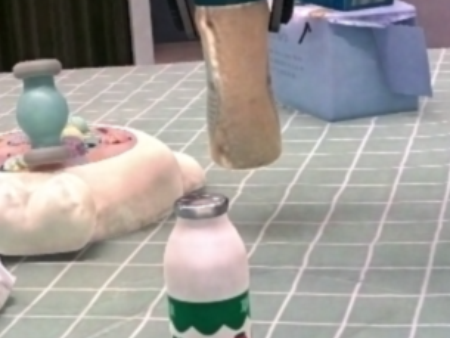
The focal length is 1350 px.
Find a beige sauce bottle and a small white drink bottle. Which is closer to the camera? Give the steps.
Beige sauce bottle: pixel (255, 145), depth ≈ 89.1 cm
Small white drink bottle: pixel (208, 247), depth ≈ 58.9 cm
Comparison: 58.9 < 89.1
Closer: small white drink bottle
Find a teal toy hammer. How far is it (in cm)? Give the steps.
Position in the image: (42, 107)
Opposite edges: (36, 60), (48, 163)
Size in pixels = √((48 - 36)² + (163 - 60)²) = 104 px
Actual size ≈ 7.2 cm
Distance from the camera = focal length · actual size / size in pixels = 1350 · 7.2 / 104 = 93.5 cm
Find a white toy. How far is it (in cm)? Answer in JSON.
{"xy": [55, 195], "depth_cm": 89.1}
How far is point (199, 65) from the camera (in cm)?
156.5
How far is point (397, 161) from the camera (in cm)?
107.0
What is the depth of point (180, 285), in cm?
59.5
